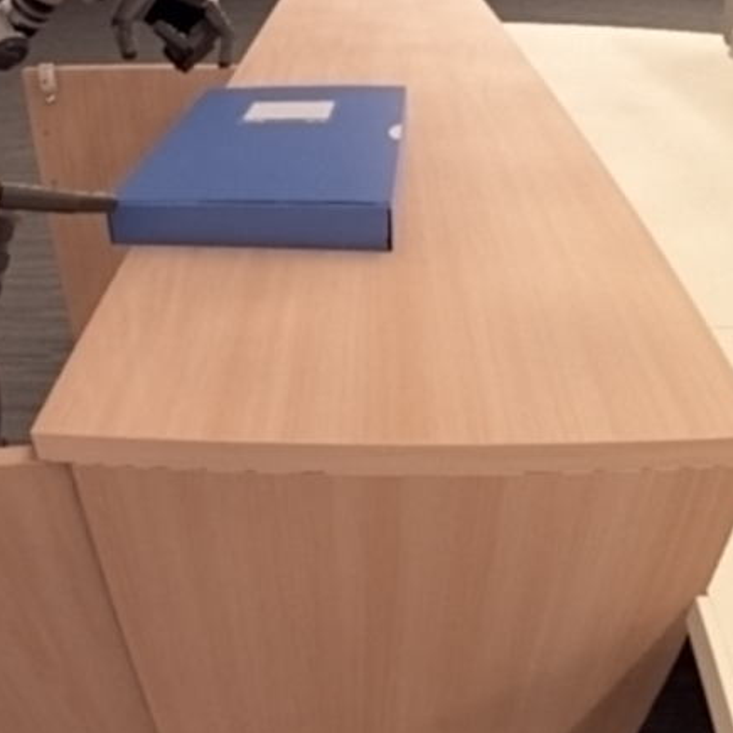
Input: Ranking the surface at [262, 605] and the blue folder seen at [216, 196] by distance from the camera, which comes out farther?
Output: blue folder seen at [216, 196]
Input: is the surface at [509, 44] more distant from the lens than the surface at [300, 560]
Write 1 for yes and 0 for no.
Output: 1
Input: Which is farther out, the surface at [445, 310] or the surface at [304, 403]?
Output: surface at [445, 310]
Input: Figure out whether the surface at [88, 524] or the surface at [83, 154] is nearer the camera.
Output: surface at [88, 524]
